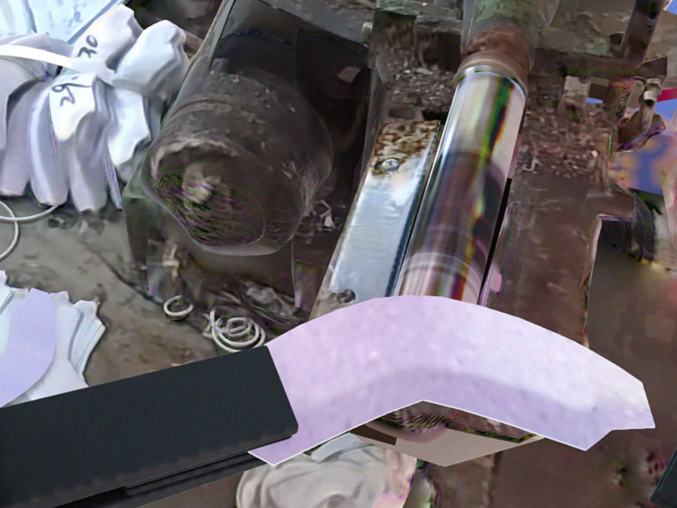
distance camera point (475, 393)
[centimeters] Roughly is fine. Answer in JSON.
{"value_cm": 26}
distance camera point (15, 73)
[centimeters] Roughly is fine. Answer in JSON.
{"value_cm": 79}
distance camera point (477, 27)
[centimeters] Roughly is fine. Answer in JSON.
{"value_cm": 56}
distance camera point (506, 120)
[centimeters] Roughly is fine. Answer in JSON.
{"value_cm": 52}
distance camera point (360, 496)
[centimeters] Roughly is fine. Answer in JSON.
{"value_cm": 63}
